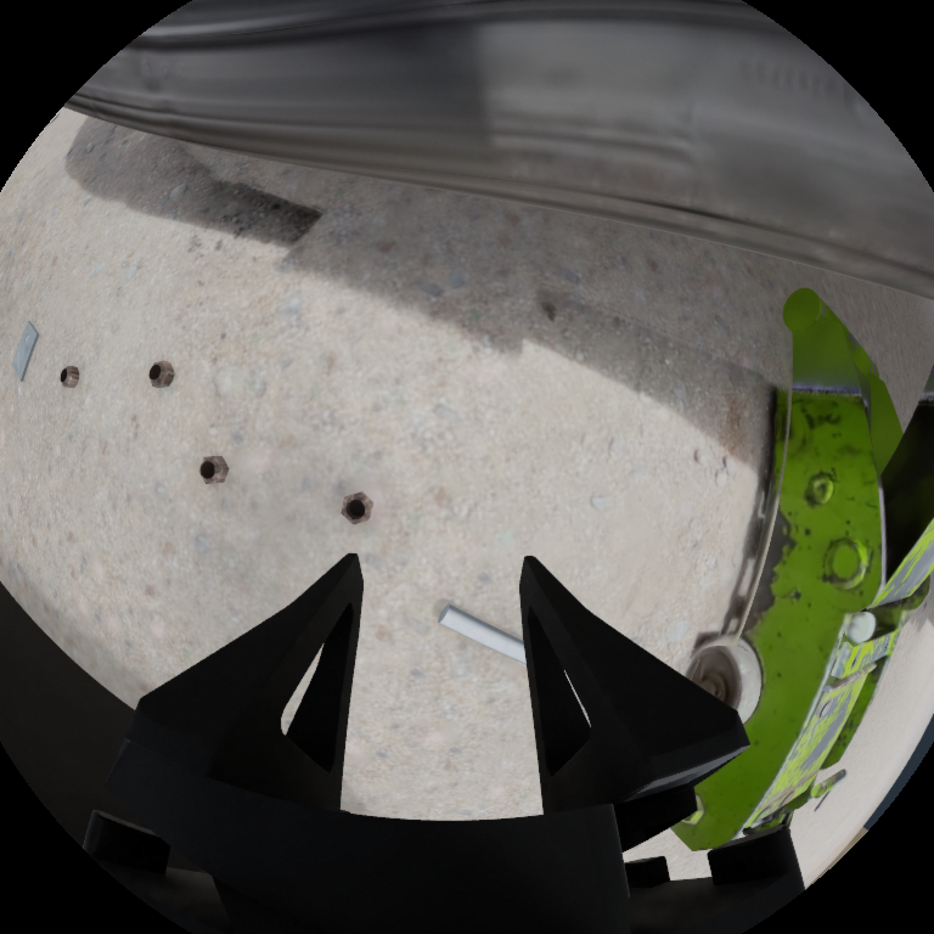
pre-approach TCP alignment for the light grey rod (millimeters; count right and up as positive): [43, -152]
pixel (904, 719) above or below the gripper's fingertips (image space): below
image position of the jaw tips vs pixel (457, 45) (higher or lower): lower
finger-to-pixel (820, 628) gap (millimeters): 344
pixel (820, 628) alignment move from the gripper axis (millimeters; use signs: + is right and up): [315, -139]
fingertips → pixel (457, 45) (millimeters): 159
